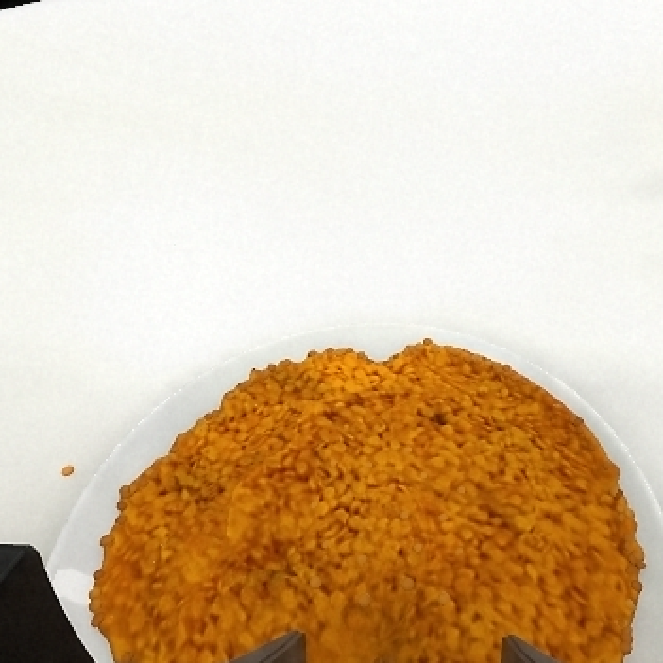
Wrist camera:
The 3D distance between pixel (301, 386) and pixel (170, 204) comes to 17.5 cm.
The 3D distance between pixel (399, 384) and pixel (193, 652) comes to 11.1 cm.
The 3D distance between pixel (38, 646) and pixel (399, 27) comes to 63.3 cm.
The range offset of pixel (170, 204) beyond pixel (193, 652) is 18.8 cm.
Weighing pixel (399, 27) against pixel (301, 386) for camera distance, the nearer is pixel (301, 386).
